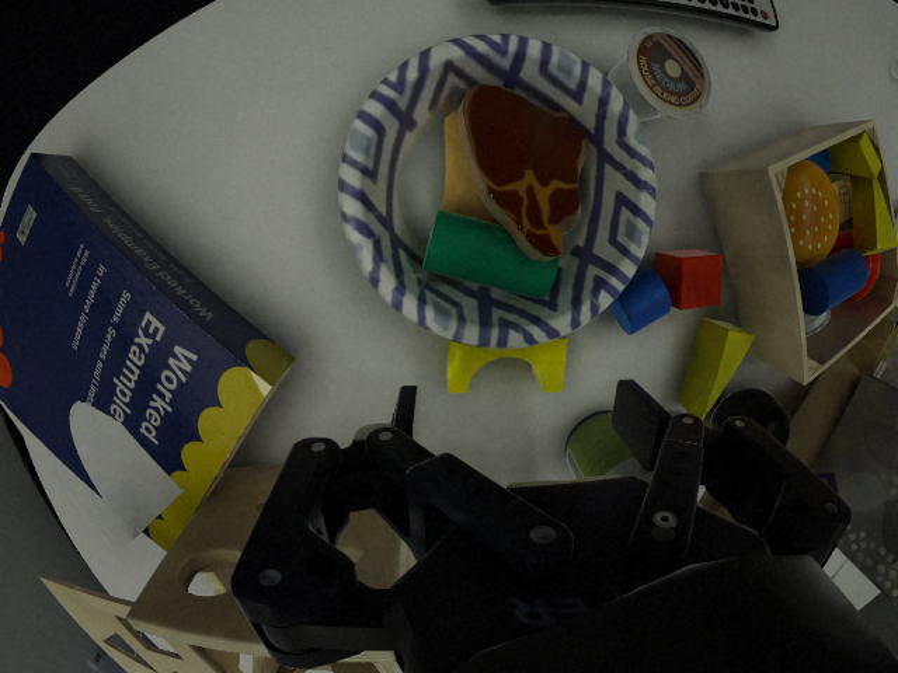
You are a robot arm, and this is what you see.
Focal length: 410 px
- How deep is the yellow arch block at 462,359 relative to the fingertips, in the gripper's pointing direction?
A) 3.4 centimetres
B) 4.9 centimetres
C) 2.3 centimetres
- A
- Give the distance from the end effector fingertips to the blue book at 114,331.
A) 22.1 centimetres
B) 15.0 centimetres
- A
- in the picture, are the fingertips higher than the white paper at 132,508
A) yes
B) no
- A
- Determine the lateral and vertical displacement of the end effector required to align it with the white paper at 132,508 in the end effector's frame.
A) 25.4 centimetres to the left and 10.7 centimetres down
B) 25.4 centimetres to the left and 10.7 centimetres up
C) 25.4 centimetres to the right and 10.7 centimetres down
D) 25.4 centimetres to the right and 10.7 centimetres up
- A
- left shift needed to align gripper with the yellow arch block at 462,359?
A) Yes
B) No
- A
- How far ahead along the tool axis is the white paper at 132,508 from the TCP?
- 1.6 centimetres
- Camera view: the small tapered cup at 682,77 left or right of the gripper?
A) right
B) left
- A
